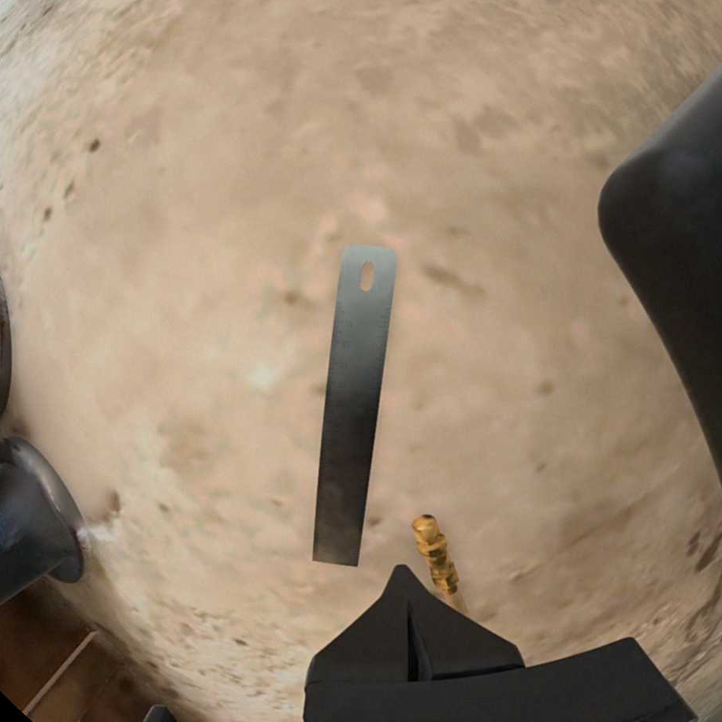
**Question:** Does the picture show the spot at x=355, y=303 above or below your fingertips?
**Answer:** Above

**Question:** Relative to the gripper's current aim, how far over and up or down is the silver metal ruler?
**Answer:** 23 millimetres to the left; 52 millimetres up

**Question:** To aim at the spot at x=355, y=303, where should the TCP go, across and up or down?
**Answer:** 21 millimetres to the left; 107 millimetres up

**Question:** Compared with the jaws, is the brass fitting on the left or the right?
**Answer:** Right

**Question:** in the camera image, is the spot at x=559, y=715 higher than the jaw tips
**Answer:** No

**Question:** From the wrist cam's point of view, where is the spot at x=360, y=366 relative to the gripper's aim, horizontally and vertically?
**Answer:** 18 millimetres to the left; 76 millimetres up

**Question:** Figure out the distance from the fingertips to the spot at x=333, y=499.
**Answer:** 75 millimetres

